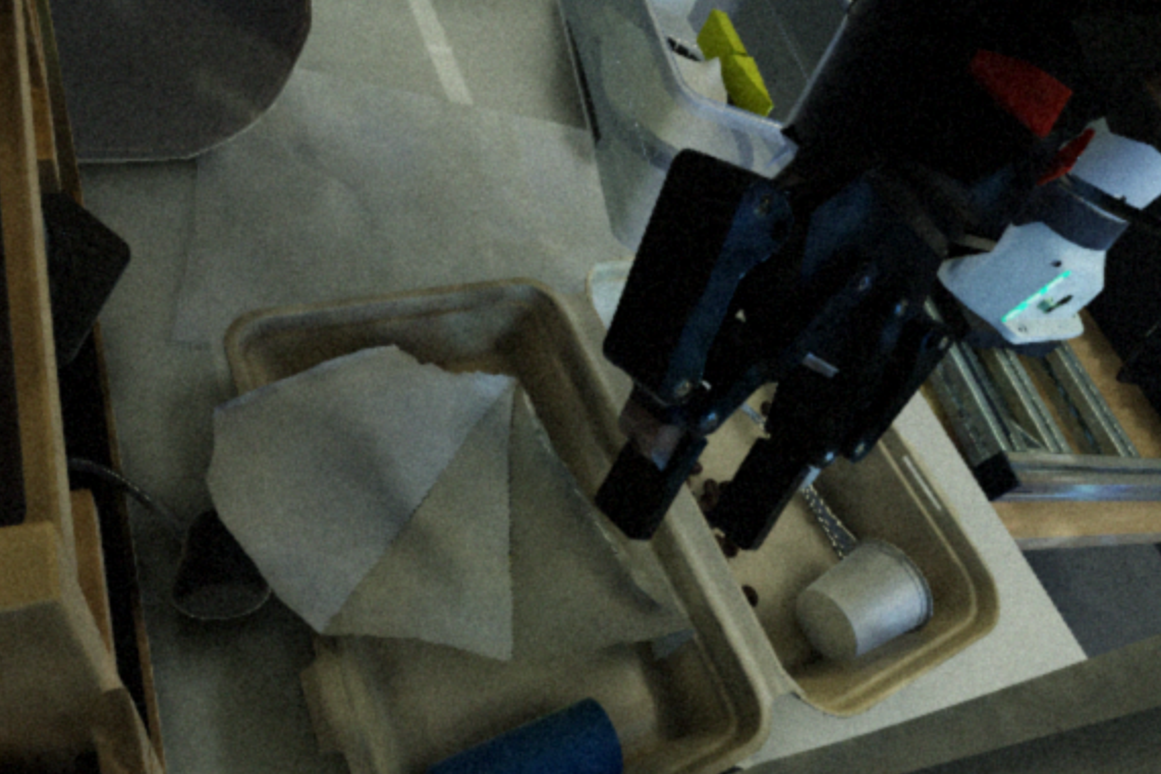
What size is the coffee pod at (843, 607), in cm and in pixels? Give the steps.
Real size ≈ 6.0 cm
Edges: (802, 628), (919, 570)
Size in pixels = sqrt((919 - 802)^2 + (628 - 570)^2) = 131 px
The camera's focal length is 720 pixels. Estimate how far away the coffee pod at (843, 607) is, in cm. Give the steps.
Distance = focal length * real size / size in pixels = 720 * 6.0 / 131 = 33.0 cm
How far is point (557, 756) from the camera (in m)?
0.236
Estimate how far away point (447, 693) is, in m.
0.260
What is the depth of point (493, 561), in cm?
25.6
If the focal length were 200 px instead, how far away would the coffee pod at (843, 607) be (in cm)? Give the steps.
Distance = focal length * real size / size in pixels = 200 * 6.0 / 131 = 9.2 cm
